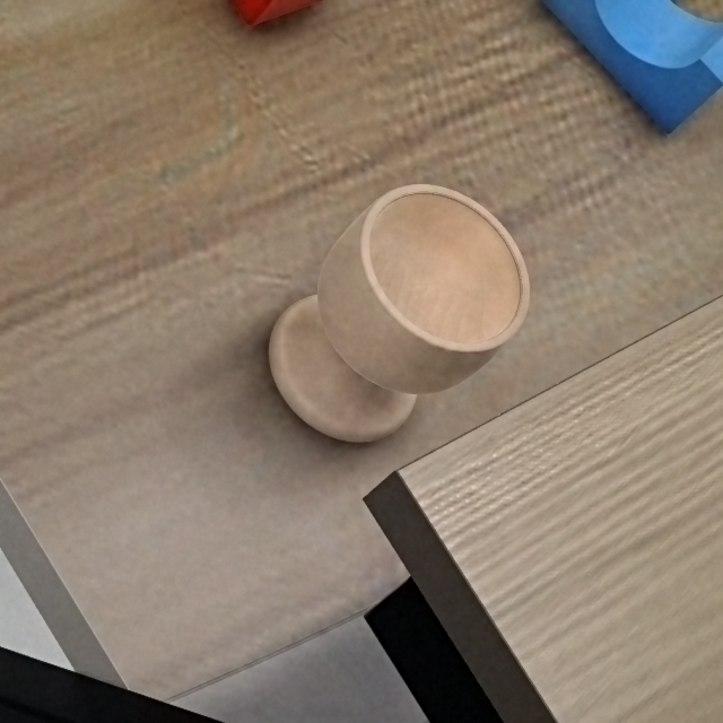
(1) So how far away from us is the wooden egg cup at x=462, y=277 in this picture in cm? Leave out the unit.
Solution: 70.0
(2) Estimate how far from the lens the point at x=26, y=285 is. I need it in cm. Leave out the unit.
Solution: 68.6
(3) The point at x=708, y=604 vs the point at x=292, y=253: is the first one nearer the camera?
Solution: yes
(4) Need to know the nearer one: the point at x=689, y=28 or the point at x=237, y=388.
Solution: point at x=237, y=388
